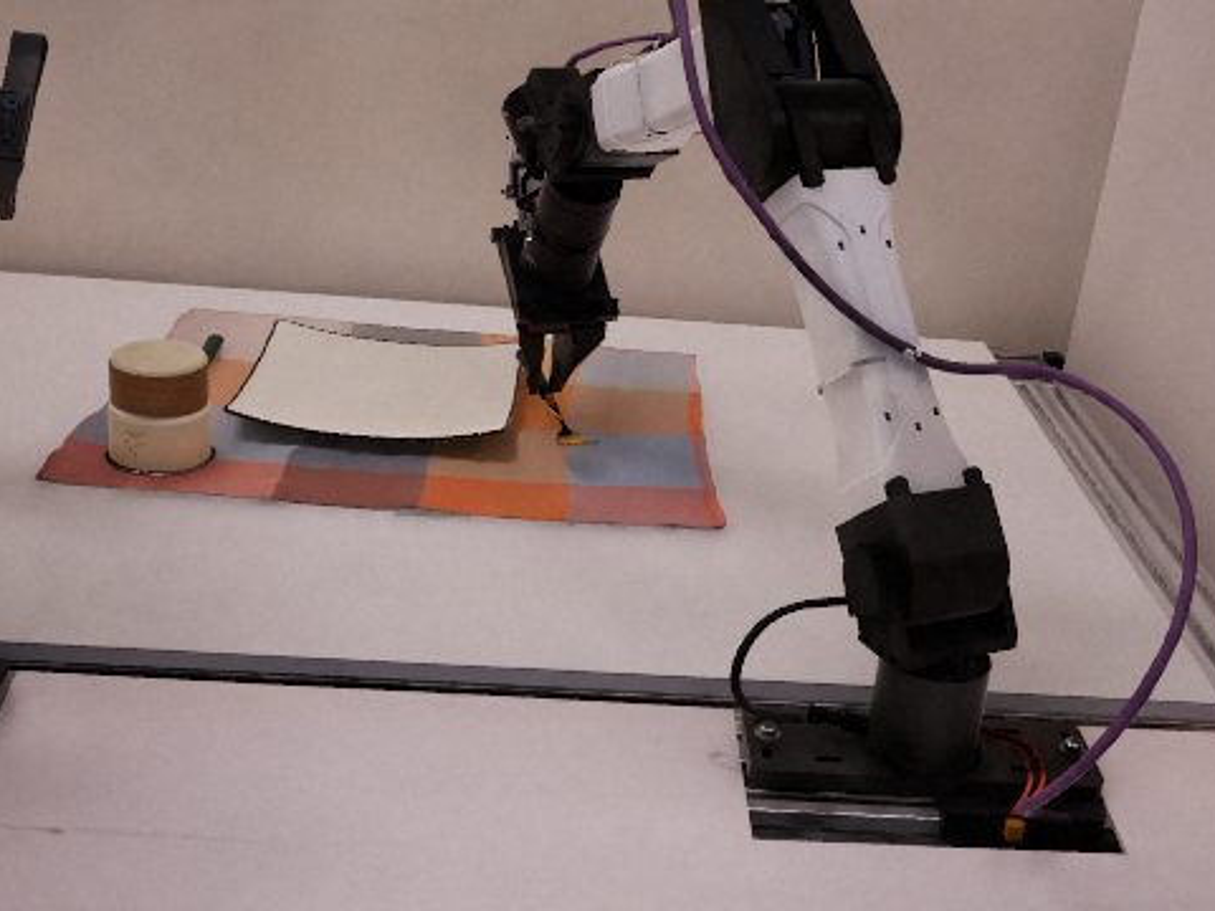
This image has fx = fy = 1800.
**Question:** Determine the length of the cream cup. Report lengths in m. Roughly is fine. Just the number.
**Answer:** 0.1

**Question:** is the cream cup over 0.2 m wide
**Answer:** no

